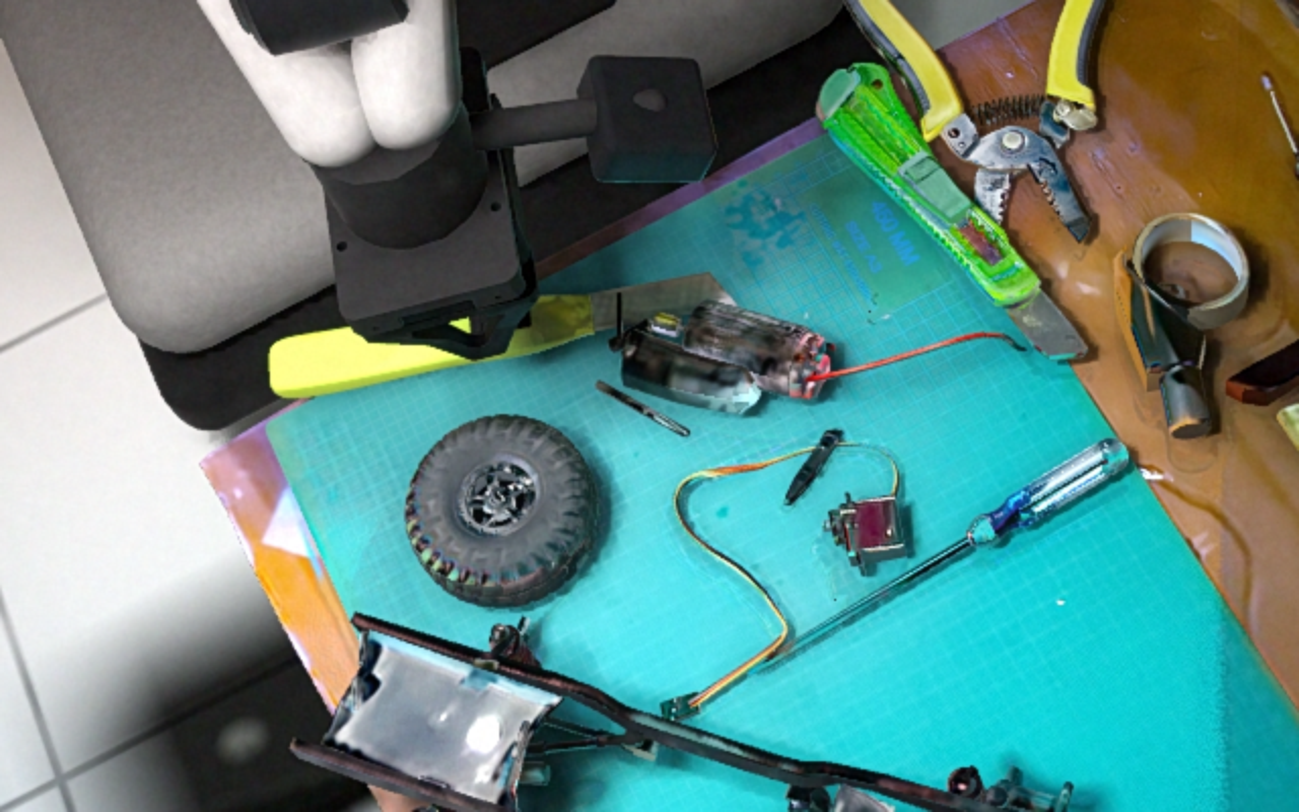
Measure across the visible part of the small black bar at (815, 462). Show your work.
True span ≈ 3.7 cm
Edges: (786, 505), (838, 429)
Span in pixels = √((838 − 786)² + (505 − 429)²) = 92 px
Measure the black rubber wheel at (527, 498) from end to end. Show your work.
True span ≈ 7.5 cm
Edges: (416, 554), (588, 468)
Span in pixels = √((588 − 416)² + (554 − 468)²) = 192 px
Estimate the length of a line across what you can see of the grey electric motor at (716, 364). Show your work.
True span ≈ 4.3 cm
Edges: (707, 409), (729, 304)
Span in pixels = √((729 − 707)² + (409 − 304)²) = 107 px
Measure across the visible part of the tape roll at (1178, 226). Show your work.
True span ≈ 5.0 cm
Edges: (1148, 223), (1243, 306)
Span in pixels = √((1243 − 1148)² + (306 − 223)²) = 126 px
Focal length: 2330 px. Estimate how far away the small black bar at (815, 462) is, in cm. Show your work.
Depth = focal length × true span ÷ span in pixels = 2330 × 3.7 ÷ 92 = 93.7 cm
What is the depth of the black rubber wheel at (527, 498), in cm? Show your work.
Depth = focal length × true span ÷ span in pixels = 2330 × 7.5 ÷ 192 = 91.0 cm
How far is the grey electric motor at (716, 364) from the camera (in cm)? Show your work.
Depth = focal length × true span ÷ span in pixels = 2330 × 4.3 ÷ 107 = 93.6 cm
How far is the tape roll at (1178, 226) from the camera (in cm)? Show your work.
Depth = focal length × true span ÷ span in pixels = 2330 × 5.0 ÷ 126 = 92.5 cm
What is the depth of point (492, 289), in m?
0.813
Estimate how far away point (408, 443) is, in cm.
96.2
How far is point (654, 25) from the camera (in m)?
1.315
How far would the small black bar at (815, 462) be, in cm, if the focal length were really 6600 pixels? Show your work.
Depth = focal length × true span ÷ span in pixels = 6600 × 3.7 ÷ 92 = 265.4 cm
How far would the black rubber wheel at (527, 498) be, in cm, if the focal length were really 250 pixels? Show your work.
Depth = focal length × true span ÷ span in pixels = 250 × 7.5 ÷ 192 = 9.8 cm
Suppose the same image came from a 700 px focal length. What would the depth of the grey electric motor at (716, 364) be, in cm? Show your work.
Depth = focal length × true span ÷ span in pixels = 700 × 4.3 ÷ 107 = 28.1 cm
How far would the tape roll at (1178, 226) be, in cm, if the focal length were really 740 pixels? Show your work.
Depth = focal length × true span ÷ span in pixels = 740 × 5.0 ÷ 126 = 29.4 cm
